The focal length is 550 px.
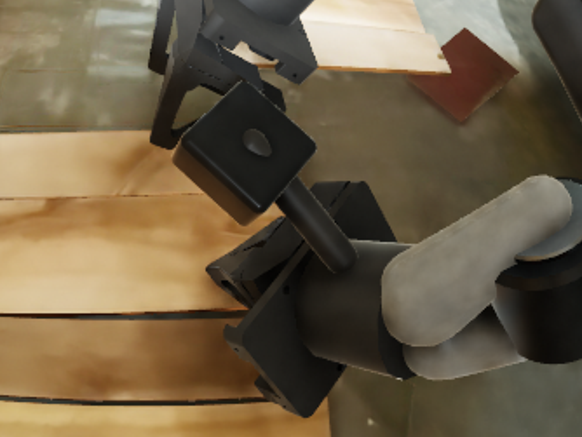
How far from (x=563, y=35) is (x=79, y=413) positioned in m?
0.468

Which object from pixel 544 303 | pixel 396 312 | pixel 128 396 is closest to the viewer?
pixel 544 303

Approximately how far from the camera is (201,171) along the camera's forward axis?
0.200 meters

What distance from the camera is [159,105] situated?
0.912ft

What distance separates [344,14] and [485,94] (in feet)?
0.484

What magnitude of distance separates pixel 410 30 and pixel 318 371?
351mm

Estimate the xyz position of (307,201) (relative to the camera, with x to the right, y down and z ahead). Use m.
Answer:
(0.006, -0.007, 0.213)

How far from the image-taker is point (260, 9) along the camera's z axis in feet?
0.837

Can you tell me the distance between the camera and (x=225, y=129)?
0.201 metres

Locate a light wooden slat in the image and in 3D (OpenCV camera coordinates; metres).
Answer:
[126, 150], at (-0.113, -0.047, 0.363)

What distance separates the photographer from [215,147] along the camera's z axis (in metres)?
0.197

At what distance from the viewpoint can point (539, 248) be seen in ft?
0.578

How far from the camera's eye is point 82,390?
0.285 m

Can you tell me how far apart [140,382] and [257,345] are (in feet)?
0.357

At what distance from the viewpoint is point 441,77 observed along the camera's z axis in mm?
465

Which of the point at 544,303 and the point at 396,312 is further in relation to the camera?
the point at 396,312

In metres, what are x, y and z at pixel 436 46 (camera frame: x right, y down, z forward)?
(0.138, -0.154, 0.477)

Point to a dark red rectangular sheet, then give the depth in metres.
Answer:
(476, 67), 0.482 metres
